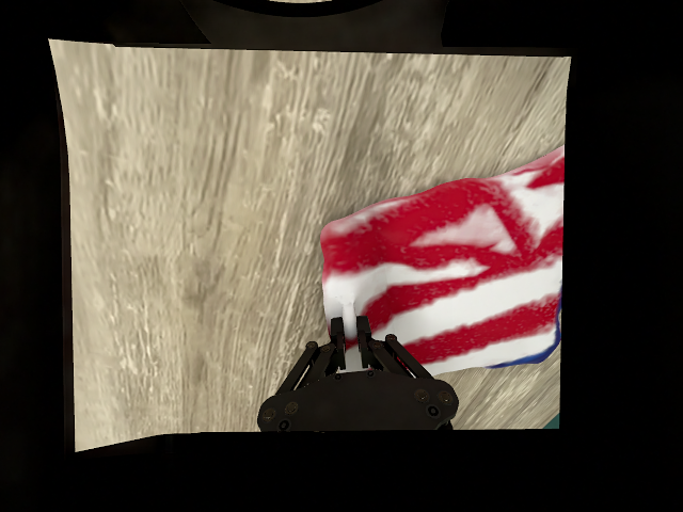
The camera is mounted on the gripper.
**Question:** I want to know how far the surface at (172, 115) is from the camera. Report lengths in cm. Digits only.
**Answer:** 15.5

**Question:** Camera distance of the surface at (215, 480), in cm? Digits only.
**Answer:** 1.2

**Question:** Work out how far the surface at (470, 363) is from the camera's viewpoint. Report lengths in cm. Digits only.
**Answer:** 25.4

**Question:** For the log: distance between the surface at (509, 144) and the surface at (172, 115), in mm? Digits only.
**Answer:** 226

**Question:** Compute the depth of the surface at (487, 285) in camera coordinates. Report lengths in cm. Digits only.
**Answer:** 21.0

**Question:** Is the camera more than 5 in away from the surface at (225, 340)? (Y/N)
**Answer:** Y

